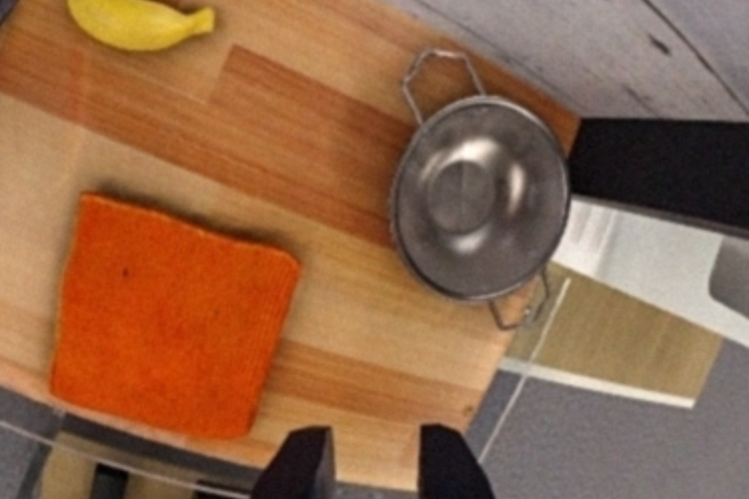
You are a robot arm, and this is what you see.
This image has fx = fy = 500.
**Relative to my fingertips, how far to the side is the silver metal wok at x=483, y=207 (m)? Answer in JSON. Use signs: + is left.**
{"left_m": -0.055}

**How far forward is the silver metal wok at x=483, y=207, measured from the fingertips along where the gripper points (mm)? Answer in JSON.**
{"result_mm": 131}

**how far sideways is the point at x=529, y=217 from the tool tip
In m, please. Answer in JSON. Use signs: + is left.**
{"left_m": -0.079}

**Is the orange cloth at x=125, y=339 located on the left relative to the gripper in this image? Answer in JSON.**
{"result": true}

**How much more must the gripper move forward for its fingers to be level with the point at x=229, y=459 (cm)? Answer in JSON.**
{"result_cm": 8.1}

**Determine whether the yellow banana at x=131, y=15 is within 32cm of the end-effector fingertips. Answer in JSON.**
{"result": true}

